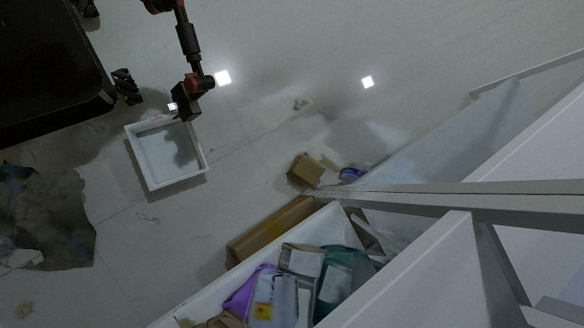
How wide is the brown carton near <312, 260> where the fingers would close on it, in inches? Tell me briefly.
About 3.7 inches.

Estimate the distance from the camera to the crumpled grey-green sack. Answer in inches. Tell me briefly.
Somewhere near 36.4 inches.

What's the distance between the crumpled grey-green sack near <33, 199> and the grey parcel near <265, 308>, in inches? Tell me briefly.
Estimated: 34.7 inches.

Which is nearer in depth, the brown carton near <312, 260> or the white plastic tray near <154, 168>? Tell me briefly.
Closer: the brown carton

